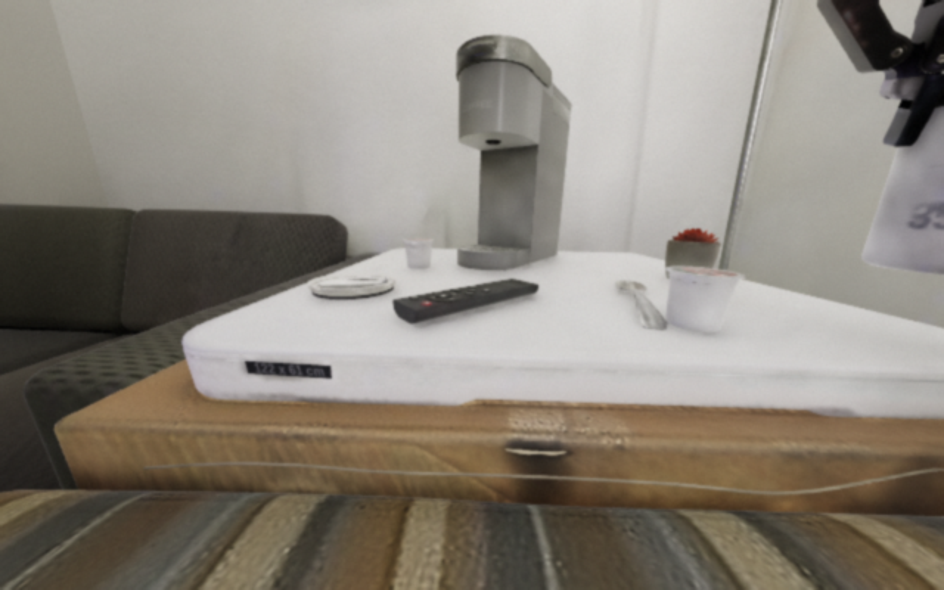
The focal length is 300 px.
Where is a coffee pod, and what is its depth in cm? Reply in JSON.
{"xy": [701, 307], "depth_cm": 22.3}
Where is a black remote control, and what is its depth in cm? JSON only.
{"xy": [419, 304], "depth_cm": 23.7}
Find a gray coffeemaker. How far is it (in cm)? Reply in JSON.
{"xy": [505, 123], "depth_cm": 40.5}
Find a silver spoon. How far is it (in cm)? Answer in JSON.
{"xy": [642, 303], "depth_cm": 27.4}
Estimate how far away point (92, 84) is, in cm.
87.1
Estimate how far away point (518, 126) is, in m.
0.414
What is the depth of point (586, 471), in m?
0.171
